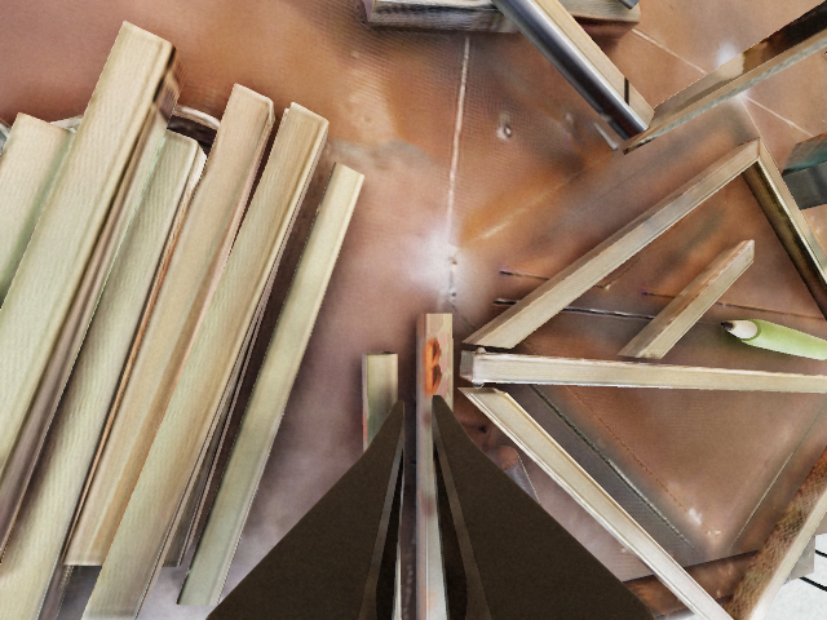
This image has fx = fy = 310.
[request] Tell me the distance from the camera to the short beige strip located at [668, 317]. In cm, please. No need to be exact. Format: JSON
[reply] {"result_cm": 18}
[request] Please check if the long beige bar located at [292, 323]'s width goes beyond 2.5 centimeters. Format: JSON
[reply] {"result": false}
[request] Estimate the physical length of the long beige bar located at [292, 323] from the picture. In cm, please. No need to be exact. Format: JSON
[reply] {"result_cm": 15}
